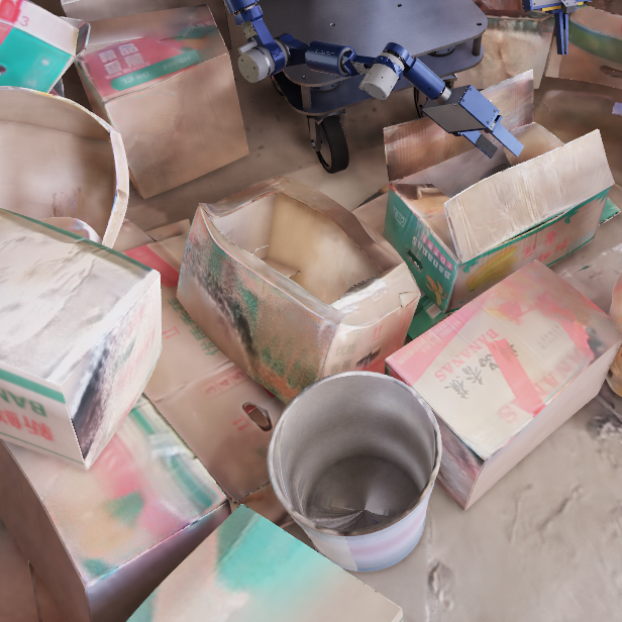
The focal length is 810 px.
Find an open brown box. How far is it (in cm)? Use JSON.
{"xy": [277, 314], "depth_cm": 152.8}
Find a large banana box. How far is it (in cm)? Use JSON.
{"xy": [72, 332], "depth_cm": 114.3}
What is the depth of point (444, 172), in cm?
187.3
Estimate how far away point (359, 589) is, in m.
1.062
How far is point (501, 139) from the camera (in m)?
1.614
